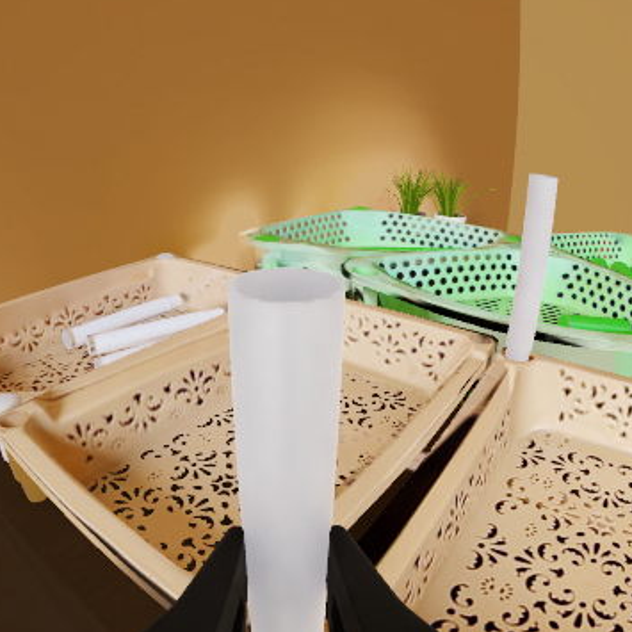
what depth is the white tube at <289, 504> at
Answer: The camera is 3.3 in from the white tube at <289, 504>.
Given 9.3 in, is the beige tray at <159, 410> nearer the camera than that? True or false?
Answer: False
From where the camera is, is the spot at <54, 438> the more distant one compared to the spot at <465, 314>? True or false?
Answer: False
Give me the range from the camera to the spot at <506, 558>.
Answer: 8.9 in, roughly.
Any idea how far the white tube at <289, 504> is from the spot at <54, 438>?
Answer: ~9.1 in
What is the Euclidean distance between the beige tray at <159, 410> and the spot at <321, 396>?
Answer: Estimated: 10.8 in.
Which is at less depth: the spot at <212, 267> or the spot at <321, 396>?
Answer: The spot at <321, 396> is closest.
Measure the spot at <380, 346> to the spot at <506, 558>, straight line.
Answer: That's roughly 8.2 in.
